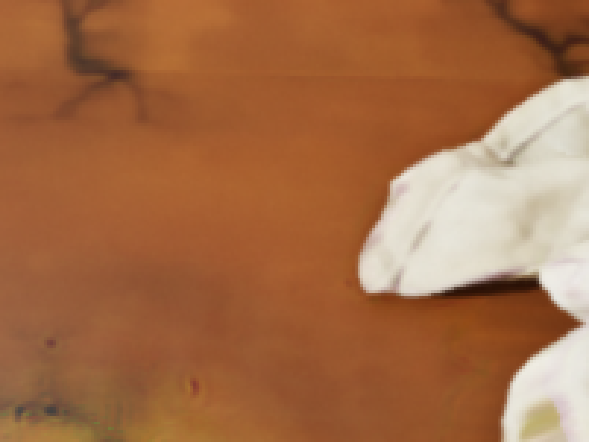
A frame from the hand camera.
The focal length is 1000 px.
The camera sees the point at [452, 159] at a depth of 35.3 centimeters.
The camera sees the point at [587, 264] at a depth of 29.5 centimeters.
The camera sees the point at [575, 153] at a depth of 36.8 centimeters.
The camera sees the point at [464, 212] at a depth of 34.8 centimeters.
The camera sees the point at [391, 285] at a depth of 35.9 centimeters.
The camera sees the point at [531, 159] at a depth of 36.8 centimeters.
Between the point at [464, 212] and the point at [452, 159], the distance is 2.0 centimeters.
